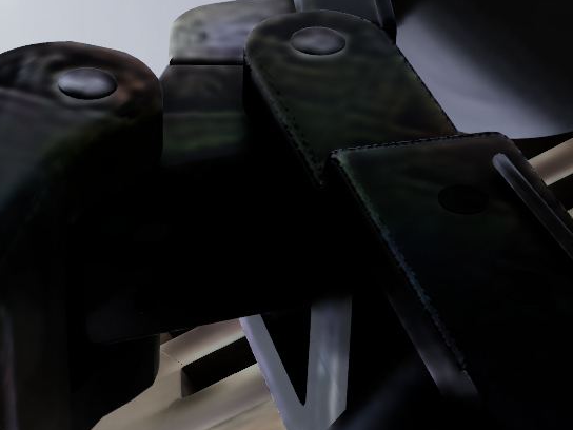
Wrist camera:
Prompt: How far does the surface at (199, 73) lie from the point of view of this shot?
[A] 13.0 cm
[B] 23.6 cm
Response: A

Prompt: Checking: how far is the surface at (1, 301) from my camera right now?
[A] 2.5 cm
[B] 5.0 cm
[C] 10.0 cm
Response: C

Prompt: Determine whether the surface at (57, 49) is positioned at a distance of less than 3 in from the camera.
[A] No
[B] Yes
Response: A

